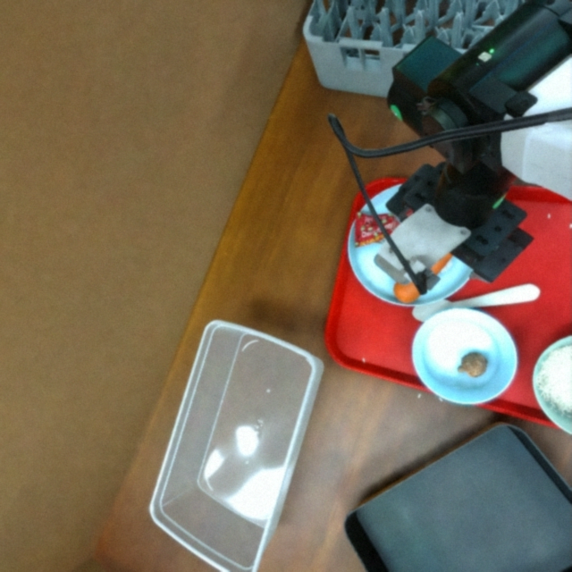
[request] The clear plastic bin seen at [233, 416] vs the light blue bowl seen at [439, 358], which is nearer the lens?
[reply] the light blue bowl
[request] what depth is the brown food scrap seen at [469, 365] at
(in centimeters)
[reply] about 46.2 centimetres
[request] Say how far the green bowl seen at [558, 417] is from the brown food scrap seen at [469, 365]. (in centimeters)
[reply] about 11.1 centimetres
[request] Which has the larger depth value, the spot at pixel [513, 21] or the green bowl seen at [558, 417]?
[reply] the green bowl seen at [558, 417]
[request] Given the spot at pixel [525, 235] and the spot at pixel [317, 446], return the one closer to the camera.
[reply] the spot at pixel [525, 235]
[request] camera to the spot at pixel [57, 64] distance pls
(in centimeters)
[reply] about 35.1 centimetres
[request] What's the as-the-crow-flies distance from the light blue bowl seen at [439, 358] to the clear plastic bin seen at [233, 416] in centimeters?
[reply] about 34.6 centimetres
